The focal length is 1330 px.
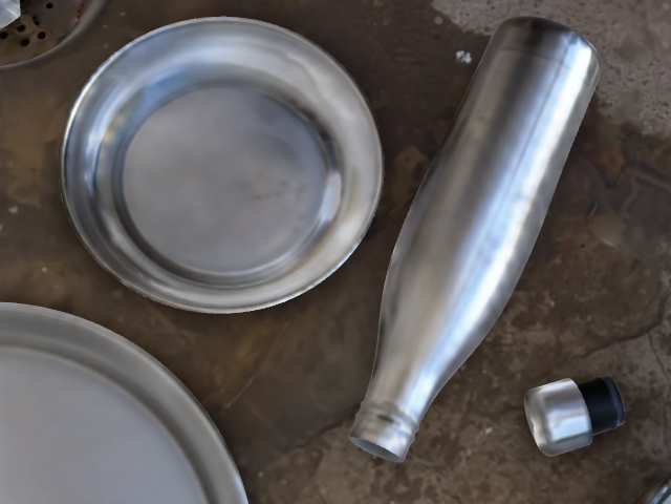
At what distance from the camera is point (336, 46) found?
78.9cm

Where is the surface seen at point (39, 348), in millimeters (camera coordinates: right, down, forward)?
(-160, 52, 721)

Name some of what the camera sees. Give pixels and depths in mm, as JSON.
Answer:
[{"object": "bottle cap", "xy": [561, 425], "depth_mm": 684}, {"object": "steel plate", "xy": [203, 204], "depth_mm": 750}, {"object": "steel water bottle", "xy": [509, 172], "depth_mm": 691}]

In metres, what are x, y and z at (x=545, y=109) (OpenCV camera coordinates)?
(0.112, -0.075, 0.706)

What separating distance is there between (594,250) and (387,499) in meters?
0.184

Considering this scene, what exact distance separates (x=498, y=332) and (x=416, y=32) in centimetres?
18.8

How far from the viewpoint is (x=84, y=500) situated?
2.283 feet

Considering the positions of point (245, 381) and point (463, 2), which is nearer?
point (245, 381)

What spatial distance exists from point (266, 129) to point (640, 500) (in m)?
0.291

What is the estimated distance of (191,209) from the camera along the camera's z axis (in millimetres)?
748

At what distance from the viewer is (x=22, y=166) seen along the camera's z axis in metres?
0.756

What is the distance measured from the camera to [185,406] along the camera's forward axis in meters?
0.698

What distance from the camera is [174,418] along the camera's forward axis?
710 millimetres

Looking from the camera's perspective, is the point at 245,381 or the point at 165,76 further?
the point at 165,76

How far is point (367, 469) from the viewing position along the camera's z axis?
0.708 meters

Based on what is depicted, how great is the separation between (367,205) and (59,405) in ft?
0.651

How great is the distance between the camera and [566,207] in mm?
760
